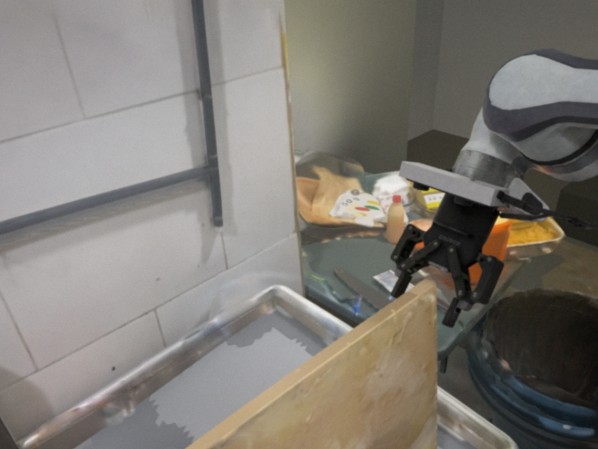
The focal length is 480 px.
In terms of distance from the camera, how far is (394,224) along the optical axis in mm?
1557

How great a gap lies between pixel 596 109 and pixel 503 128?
92mm

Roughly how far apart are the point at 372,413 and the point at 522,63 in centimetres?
45.9

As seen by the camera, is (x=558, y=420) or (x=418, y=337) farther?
(x=558, y=420)

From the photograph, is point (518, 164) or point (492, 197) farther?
point (518, 164)

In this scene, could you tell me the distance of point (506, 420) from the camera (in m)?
1.266

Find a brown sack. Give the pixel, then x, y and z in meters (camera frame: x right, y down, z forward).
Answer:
(321, 194), at (0.084, -0.111, 1.758)

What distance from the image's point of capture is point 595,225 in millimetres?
520

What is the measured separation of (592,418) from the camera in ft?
3.773

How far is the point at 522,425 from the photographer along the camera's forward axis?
4.043 ft

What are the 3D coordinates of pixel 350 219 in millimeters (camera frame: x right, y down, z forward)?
(175, -17, 1617)

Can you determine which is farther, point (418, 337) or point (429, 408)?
point (429, 408)

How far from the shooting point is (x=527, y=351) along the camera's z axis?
1.615 metres

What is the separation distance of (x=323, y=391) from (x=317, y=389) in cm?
1.2

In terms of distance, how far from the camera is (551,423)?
1180mm

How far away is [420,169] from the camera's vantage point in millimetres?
592

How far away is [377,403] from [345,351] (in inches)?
5.10

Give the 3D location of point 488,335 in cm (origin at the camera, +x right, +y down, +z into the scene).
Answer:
(55.4, 32.3, 139.5)

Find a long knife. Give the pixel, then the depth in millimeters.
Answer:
(374, 299), 1335 millimeters
